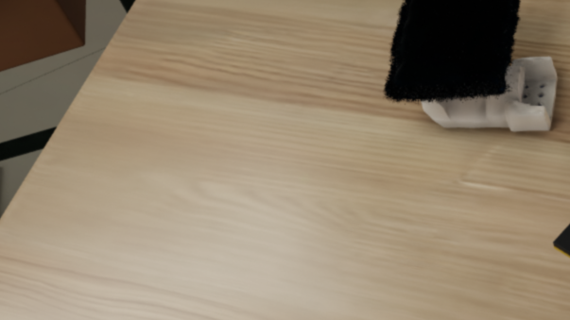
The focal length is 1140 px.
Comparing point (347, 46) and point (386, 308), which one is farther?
point (347, 46)

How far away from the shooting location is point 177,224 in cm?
77.7

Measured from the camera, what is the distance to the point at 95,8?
2151mm

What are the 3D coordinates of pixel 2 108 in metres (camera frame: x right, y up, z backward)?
(-0.505, 0.093, -2.055)

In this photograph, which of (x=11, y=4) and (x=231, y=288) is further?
(x=11, y=4)

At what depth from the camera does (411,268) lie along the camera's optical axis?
0.70 m

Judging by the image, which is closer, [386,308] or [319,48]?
[386,308]

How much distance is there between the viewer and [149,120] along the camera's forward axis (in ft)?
2.77

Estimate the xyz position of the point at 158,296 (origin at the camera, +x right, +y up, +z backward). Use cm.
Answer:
(-8.3, -9.0, -74.3)

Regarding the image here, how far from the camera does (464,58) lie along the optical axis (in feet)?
2.29

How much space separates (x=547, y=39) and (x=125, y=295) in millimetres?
336

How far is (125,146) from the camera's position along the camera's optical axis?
83.6cm

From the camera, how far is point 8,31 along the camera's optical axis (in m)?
1.12

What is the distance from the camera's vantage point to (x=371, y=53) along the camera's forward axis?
82.2cm

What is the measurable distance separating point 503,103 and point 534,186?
0.06 m

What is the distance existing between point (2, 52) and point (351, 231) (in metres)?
0.55

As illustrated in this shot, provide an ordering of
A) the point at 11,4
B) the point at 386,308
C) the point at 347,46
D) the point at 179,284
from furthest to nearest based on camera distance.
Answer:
the point at 11,4 → the point at 347,46 → the point at 179,284 → the point at 386,308

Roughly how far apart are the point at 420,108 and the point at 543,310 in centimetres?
18.2

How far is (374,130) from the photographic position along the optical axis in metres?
0.78

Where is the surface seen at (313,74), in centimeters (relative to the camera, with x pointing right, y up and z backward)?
(2.1, 6.2, -82.6)

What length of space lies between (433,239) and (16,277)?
11.47 inches

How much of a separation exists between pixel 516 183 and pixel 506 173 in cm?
1.1

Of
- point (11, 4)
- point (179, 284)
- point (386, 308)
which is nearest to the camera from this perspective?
point (386, 308)
